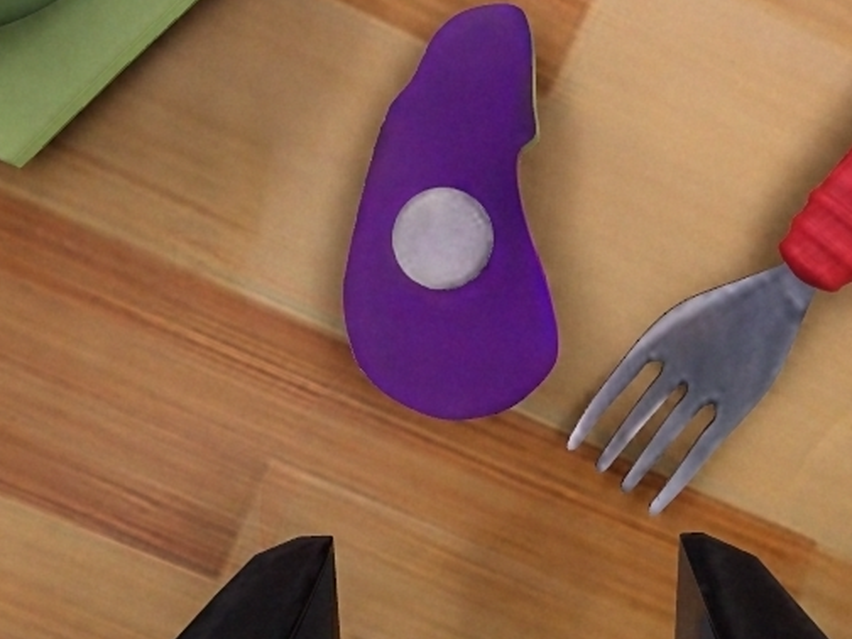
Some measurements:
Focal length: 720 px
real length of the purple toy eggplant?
Probably 63mm.
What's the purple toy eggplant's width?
Something like 29mm.
